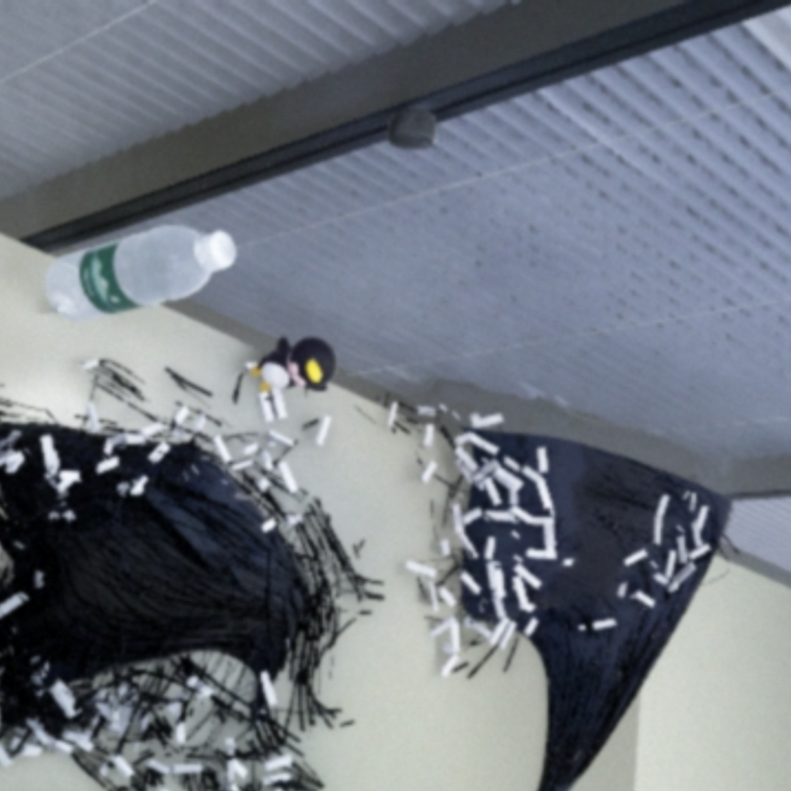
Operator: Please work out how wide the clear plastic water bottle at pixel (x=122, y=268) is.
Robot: 6cm
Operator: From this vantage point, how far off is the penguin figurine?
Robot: 144cm
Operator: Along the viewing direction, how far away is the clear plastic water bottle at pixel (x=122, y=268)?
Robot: 119cm
